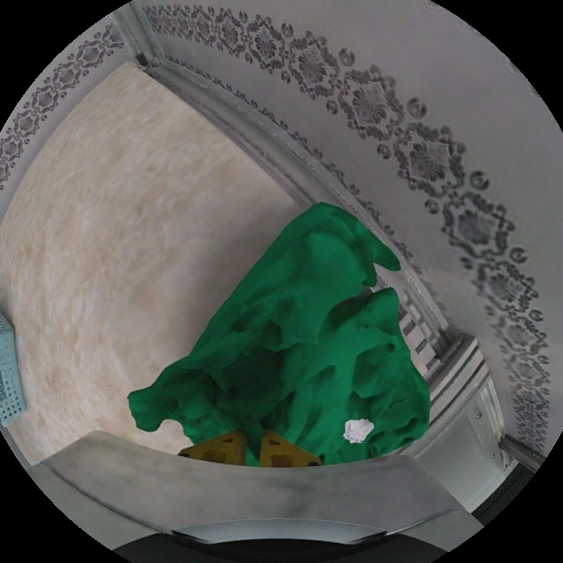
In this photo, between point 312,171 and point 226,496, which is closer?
point 226,496

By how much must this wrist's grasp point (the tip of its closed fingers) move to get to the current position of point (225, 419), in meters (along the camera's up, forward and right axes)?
(0.001, 0.011, -0.019)

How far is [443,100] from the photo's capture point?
68 millimetres

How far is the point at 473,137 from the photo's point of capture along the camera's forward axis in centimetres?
7.0

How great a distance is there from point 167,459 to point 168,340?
19.6cm

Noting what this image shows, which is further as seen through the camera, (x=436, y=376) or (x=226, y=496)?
(x=436, y=376)

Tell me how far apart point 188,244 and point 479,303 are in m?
0.284

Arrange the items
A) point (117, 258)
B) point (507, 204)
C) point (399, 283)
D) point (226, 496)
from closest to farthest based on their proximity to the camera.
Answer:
1. point (226, 496)
2. point (507, 204)
3. point (117, 258)
4. point (399, 283)

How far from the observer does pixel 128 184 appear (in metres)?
0.184

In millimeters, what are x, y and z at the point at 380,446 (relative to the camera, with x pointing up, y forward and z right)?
(-143, 138, 85)

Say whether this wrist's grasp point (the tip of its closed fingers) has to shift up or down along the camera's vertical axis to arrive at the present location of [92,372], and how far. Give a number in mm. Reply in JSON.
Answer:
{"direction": "down", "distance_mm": 27}

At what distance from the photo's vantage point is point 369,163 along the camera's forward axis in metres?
0.169

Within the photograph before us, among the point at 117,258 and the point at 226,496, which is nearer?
the point at 226,496

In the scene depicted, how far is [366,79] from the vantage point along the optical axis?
3.77 inches

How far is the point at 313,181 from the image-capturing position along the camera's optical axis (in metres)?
0.231

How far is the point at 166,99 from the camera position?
0.187 metres

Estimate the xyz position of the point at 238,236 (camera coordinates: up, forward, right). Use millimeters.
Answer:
(39, 183, -37)

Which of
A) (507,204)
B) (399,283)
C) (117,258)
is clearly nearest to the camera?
(507,204)

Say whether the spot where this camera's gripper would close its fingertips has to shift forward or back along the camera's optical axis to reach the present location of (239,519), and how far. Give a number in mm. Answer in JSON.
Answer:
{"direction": "back", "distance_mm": 89}

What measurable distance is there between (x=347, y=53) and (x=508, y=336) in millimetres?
276

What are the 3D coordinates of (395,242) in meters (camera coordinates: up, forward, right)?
(0.045, 0.228, 0.132)

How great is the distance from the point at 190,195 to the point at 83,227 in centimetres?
15.5

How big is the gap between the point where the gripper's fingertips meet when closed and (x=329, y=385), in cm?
6.7

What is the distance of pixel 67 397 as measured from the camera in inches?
6.95

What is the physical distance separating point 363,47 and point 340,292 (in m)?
0.153

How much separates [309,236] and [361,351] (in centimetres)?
11.1

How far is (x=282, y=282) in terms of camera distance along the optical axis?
0.094m
